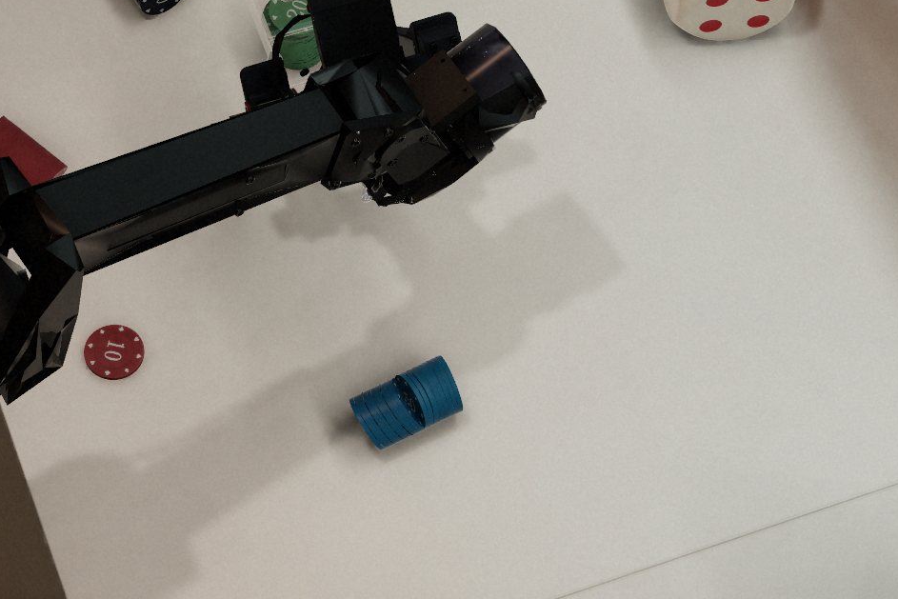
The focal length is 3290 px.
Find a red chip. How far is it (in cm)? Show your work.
Position in the image: (119, 350)
Endpoints: (83, 352), (144, 352)
Apparent size = 144 - 83 = 61 px
Actual size ≈ 3.9 cm
Distance = focal length * actual size / apparent size = 3290 * 3.9 / 61 = 210.3 cm
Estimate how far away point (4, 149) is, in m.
2.152
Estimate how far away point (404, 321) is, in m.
2.147
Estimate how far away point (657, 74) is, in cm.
224.5
